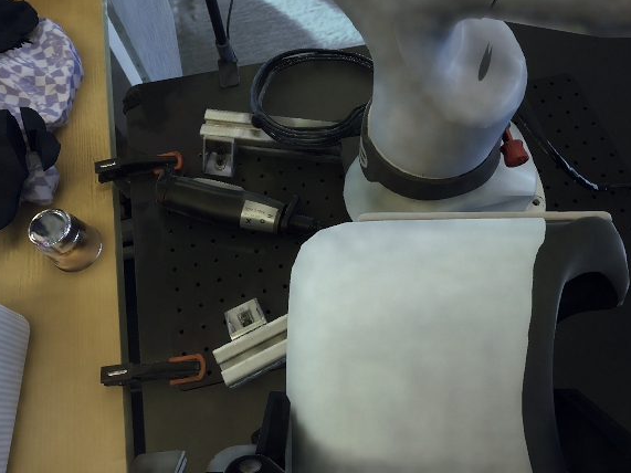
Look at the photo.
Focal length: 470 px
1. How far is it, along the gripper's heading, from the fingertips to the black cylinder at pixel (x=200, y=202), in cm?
41.0 cm
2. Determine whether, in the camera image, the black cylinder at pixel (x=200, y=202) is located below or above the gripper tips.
Above
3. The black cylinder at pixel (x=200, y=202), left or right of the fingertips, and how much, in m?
Left: 0.172 m
